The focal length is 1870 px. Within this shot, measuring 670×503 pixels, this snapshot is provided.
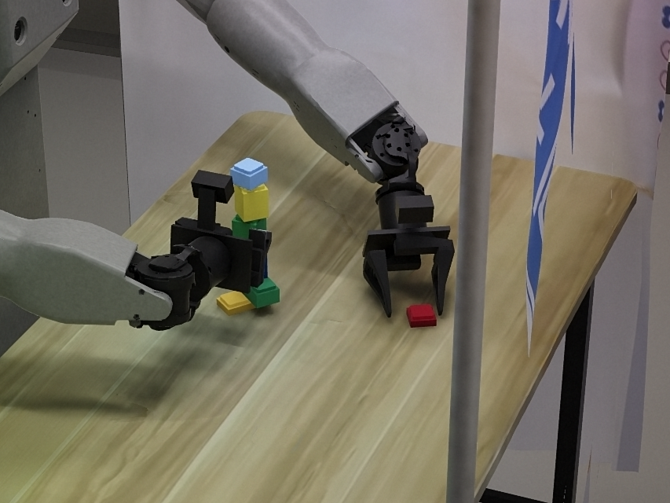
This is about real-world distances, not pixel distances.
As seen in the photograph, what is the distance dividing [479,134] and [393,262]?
97.0 centimetres

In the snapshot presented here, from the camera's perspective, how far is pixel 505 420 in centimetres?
209.6

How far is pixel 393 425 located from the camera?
208.5 cm

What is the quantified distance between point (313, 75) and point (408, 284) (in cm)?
29.2

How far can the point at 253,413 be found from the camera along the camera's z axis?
2104 millimetres

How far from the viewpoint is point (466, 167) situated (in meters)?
1.364

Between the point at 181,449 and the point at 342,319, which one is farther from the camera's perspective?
the point at 342,319

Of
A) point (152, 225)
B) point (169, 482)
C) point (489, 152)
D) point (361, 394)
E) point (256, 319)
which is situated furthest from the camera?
point (152, 225)

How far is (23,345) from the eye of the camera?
7.292ft

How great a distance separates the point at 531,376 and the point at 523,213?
390mm

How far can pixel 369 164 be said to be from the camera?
233.6 centimetres

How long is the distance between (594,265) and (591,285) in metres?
0.244

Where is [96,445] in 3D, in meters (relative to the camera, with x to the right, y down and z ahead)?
(-0.262, 0.212, 2.051)

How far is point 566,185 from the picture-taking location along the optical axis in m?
2.577

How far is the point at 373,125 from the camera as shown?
2428 millimetres

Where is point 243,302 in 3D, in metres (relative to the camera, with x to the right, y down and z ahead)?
(-0.111, 0.063, 2.287)

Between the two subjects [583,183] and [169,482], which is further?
[583,183]
